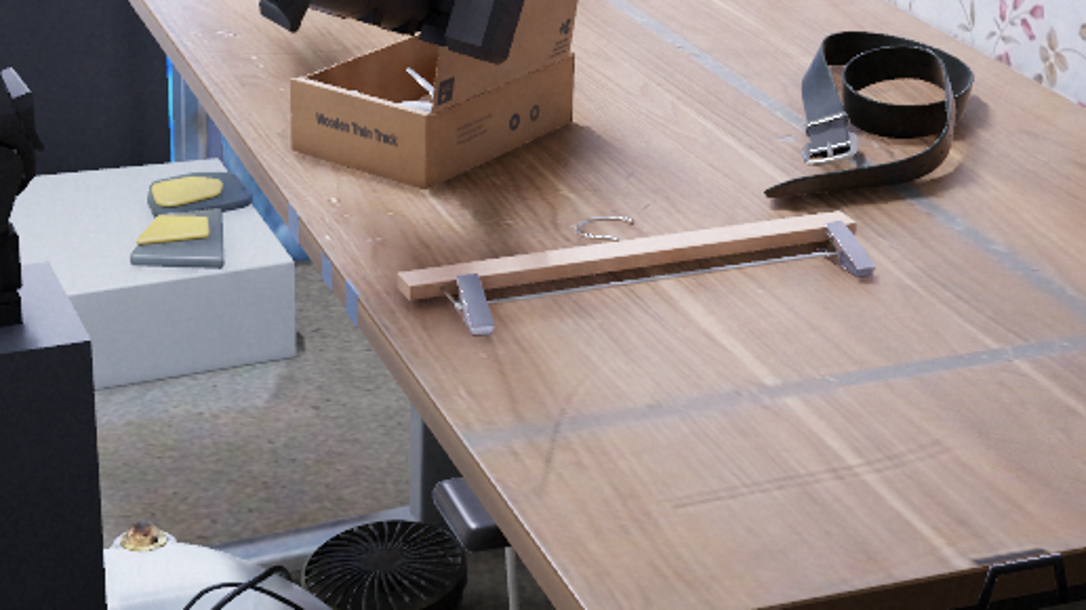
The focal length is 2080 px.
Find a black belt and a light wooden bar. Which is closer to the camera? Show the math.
Black belt: pixel (828, 120), depth ≈ 175.2 cm
Light wooden bar: pixel (699, 240), depth ≈ 151.3 cm
Compare the depths: 151.3 < 175.2
Answer: light wooden bar
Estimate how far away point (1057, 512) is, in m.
1.191
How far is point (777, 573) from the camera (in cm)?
113.0
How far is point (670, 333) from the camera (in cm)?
140.6
